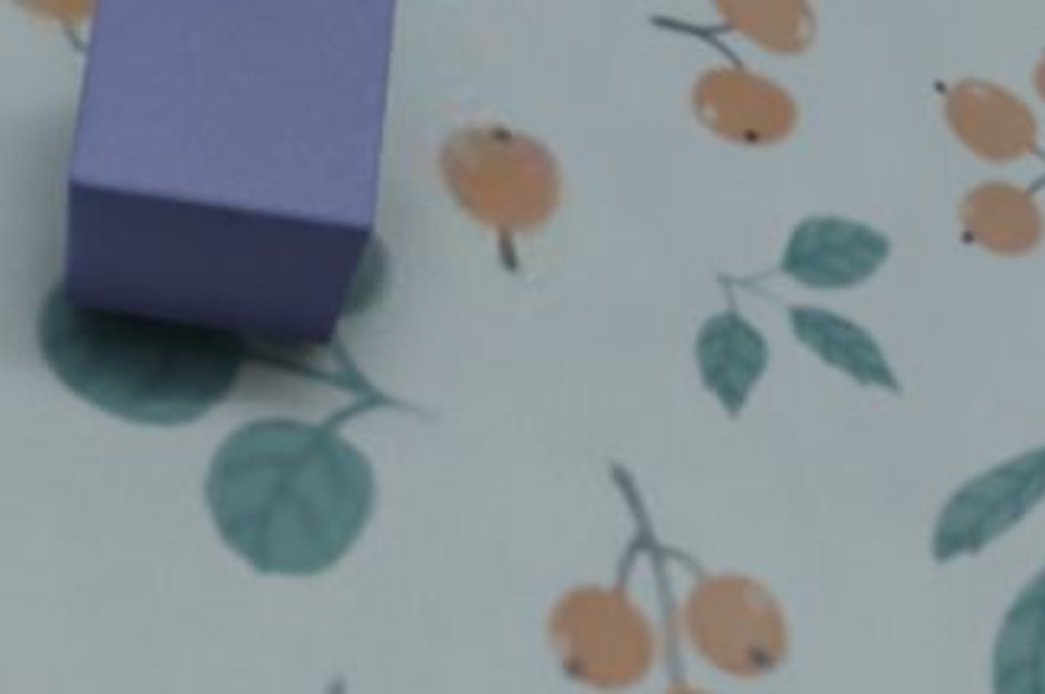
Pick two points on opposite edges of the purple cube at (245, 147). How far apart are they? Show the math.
Real size ≈ 5.2 cm
Edges: (77, 121), (379, 168)
Size in pixels = √((379 − 77)² + (168 − 121)²) = 306 px
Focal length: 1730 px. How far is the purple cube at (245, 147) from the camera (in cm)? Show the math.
Depth = focal length × real size ÷ size in pixels = 1730 × 5.2 ÷ 306 = 29.4 cm
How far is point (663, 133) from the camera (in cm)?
39.1
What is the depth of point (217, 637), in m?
0.32
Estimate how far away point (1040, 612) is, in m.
0.37
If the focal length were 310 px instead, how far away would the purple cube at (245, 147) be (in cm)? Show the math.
Depth = focal length × real size ÷ size in pixels = 310 × 5.2 ÷ 306 = 5.3 cm
